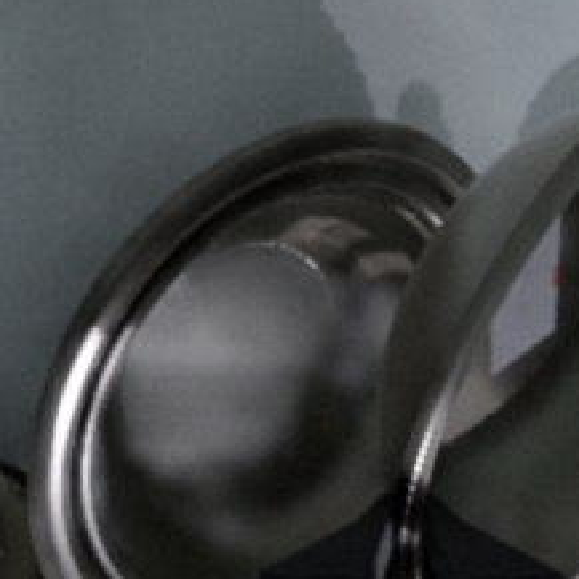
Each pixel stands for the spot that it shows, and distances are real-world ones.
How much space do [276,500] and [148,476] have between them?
0.08 metres

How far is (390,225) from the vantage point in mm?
311

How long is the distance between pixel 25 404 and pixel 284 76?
0.17m

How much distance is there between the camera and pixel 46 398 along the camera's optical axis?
0.20 m

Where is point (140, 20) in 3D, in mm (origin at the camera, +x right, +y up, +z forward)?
(-58, 101, 249)

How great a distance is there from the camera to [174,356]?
30.6cm

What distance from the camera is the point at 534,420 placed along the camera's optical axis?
284mm

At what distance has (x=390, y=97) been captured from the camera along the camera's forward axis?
0.34 metres

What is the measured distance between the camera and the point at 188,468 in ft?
1.09

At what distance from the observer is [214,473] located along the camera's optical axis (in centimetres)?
34.5

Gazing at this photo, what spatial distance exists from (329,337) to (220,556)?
125 millimetres

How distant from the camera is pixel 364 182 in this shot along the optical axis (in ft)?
0.86

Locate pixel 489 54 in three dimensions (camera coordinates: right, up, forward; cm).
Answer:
(10.8, 13.7, 37.7)

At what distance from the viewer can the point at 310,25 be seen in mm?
298

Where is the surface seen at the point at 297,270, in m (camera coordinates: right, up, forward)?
(0.004, 0.009, 0.336)

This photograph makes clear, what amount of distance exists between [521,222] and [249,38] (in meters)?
0.19
